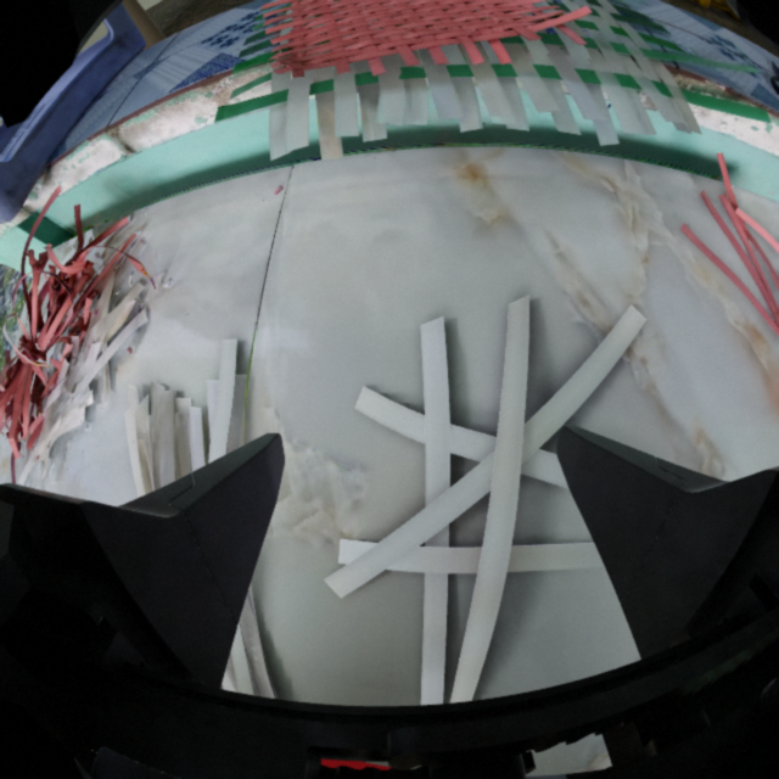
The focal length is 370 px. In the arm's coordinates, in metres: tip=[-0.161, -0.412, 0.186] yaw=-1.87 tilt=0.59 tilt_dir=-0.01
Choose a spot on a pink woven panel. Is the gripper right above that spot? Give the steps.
Pink woven panel: pixel (362, 49)
Where the gripper would land: (446, 454)
Gap right in the picture ~ -0.033 m
Gap up in the picture ~ 0.297 m
Picture right, in the arm's axes = (cos(yaw), sin(yaw)) = (cos(-1.87), sin(-1.87)) = (-0.295, -0.956)
Picture up, in the arm's axes = (-sin(yaw), cos(yaw)) = (0.956, -0.295)
Move = gap right * picture right + gap up * picture up = -0.033 * (-0.295, -0.956) + 0.297 * (0.956, -0.295) = (0.294, -0.056) m
New position = tip + move = (-0.161, -0.412) + (0.294, -0.056) = (0.133, -0.468) m
Distance to move = sqrt(0.294**2 + (-0.056)**2) = 0.299 m
Lined up (within 0.02 m)? 0.299 >= 0.02, so no
